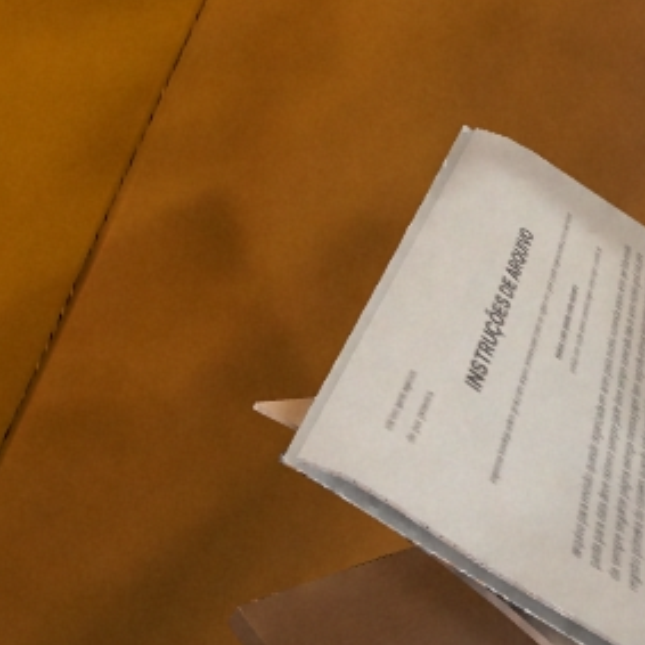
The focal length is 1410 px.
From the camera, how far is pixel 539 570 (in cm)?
27.5

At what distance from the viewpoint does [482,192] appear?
400 mm

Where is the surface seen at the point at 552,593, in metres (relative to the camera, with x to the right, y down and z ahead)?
(0.044, 0.052, 0.271)

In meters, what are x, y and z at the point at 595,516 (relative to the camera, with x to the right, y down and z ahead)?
(0.059, 0.041, 0.301)

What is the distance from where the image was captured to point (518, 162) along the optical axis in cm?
43.4

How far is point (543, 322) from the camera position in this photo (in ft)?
1.169

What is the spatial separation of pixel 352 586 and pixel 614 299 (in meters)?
0.108

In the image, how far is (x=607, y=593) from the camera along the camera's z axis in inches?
11.01

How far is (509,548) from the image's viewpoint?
10.87 inches

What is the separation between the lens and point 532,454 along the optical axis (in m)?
0.306

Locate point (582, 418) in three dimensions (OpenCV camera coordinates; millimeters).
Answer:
(61, 23, 330)

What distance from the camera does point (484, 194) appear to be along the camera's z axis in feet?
1.311

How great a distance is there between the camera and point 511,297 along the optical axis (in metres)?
0.357
